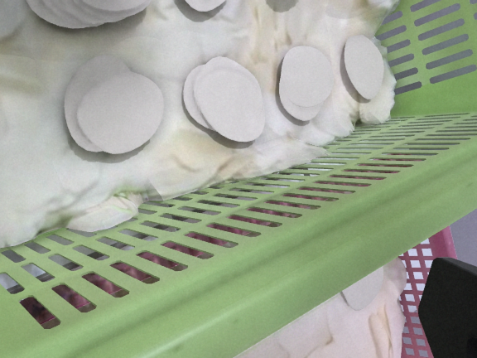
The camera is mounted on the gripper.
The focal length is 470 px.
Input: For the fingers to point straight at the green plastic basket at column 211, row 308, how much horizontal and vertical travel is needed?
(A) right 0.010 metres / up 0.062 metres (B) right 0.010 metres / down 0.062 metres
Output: B
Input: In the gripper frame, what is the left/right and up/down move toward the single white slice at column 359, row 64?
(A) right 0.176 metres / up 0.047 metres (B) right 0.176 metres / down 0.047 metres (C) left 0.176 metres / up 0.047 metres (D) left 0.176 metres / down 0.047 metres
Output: B
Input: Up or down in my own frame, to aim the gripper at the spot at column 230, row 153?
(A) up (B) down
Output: B
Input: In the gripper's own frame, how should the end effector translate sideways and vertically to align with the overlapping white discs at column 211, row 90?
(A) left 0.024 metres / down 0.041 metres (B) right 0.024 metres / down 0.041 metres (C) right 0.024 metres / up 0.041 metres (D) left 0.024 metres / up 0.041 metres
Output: B
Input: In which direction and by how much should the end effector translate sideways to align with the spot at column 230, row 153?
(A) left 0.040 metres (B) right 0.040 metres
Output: B
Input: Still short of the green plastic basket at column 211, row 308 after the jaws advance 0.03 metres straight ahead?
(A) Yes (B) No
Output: A
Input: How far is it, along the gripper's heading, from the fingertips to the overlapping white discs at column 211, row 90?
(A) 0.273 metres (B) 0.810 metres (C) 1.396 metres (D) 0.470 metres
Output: A
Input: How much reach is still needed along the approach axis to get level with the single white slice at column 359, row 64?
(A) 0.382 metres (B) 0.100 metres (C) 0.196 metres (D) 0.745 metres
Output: A
